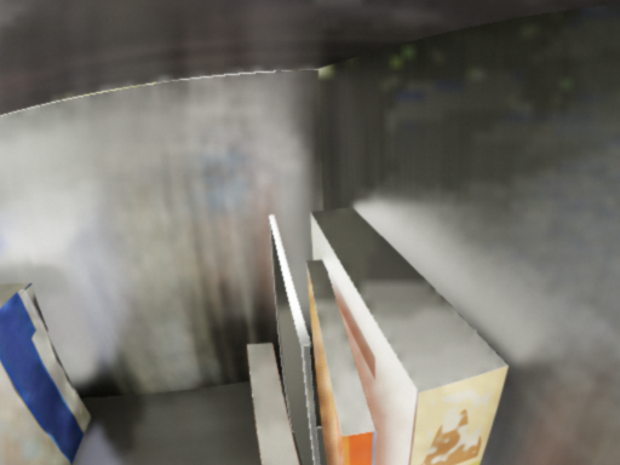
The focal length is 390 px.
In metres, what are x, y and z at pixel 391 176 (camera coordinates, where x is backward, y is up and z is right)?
(-0.194, 0.029, 0.042)

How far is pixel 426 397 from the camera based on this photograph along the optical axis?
10.4 cm

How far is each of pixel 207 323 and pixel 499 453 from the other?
1.128ft

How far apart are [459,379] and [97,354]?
1.394 feet

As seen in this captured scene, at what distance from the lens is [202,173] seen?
35.4 cm

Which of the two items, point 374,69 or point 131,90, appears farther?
point 131,90

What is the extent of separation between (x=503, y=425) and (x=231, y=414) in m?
0.342

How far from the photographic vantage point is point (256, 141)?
0.353m

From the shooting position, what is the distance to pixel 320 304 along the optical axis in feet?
0.635

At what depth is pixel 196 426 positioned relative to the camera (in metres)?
0.372

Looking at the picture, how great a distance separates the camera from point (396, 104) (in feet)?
0.577

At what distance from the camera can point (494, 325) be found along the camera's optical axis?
0.381 ft

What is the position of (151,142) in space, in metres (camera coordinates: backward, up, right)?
(-0.335, 0.082, -0.149)

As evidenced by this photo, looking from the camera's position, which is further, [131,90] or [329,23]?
[131,90]

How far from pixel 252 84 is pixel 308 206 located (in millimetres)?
131

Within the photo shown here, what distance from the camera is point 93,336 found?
38.7cm

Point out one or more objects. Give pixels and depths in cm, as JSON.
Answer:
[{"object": "paperback", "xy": [359, 463], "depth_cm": 11.9}]

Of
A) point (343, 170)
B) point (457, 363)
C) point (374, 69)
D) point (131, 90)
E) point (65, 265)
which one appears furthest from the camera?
point (65, 265)
